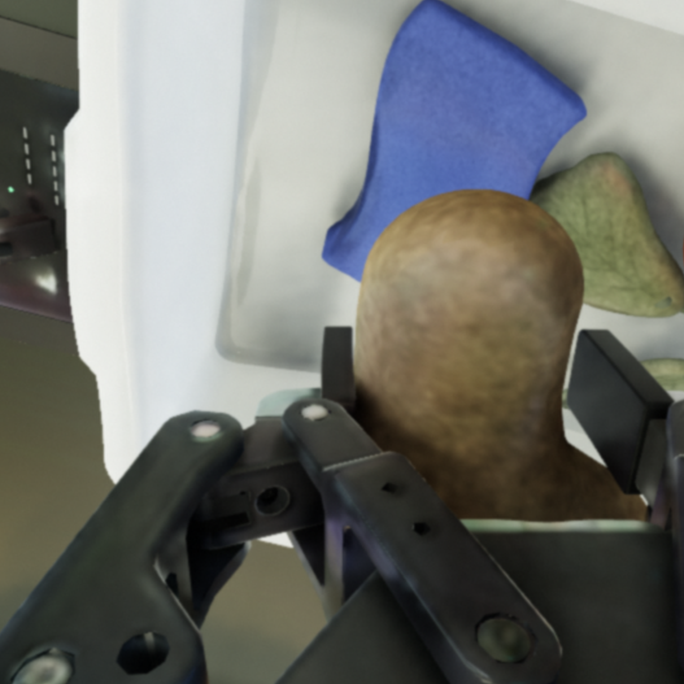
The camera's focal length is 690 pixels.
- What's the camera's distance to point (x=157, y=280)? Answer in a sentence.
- Its depth is about 25.4cm.
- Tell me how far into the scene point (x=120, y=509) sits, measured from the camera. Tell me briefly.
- Maybe 9.7cm.
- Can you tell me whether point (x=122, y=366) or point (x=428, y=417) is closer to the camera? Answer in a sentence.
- Point (x=428, y=417) sits closer.
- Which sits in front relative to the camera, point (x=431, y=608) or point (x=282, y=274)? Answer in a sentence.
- Point (x=431, y=608) is the nearer one.
